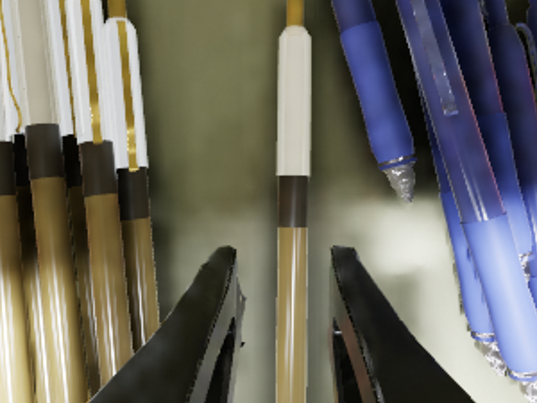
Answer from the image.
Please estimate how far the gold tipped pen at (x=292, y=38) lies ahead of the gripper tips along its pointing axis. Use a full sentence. Counting only the direction the gripper points, the gold tipped pen at (x=292, y=38) is ahead of the jaw tips by 64mm.
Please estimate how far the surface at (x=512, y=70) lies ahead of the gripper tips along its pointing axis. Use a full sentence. Counting only the direction the gripper points, the surface at (x=512, y=70) is ahead of the jaw tips by 59mm.
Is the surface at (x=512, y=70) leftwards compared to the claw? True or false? False
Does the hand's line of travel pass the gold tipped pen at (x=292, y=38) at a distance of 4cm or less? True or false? True
